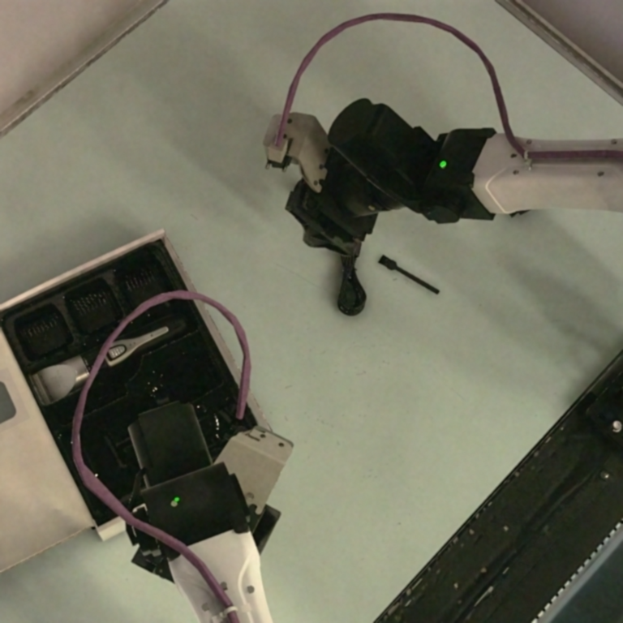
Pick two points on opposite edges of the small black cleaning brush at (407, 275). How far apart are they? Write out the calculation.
Real size ~ 8.0 cm
Opposite edges: (380, 258), (437, 294)
Size in the image = sqrt((437 - 380)**2 + (294 - 258)**2) = 67 px
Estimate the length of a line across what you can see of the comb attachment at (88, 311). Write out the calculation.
Real size ~ 4.6 cm
Opposite edges: (74, 318), (112, 300)
Size in the image = sqrt((112 - 74)**2 + (318 - 300)**2) = 42 px
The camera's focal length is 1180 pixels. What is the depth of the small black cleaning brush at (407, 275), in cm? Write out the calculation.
Depth = focal length * real size / size in the image = 1180 * 8.0 / 67 = 140.9 cm
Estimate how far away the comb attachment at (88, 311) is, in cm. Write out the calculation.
Depth = focal length * real size / size in the image = 1180 * 4.6 / 42 = 129.2 cm
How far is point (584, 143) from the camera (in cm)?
102.4
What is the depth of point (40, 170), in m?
1.408
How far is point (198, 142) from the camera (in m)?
1.432
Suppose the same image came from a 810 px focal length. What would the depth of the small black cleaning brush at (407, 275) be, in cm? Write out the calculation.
Depth = focal length * real size / size in the image = 810 * 8.0 / 67 = 96.7 cm
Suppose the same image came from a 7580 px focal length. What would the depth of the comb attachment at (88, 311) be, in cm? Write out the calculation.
Depth = focal length * real size / size in the image = 7580 * 4.6 / 42 = 830.2 cm
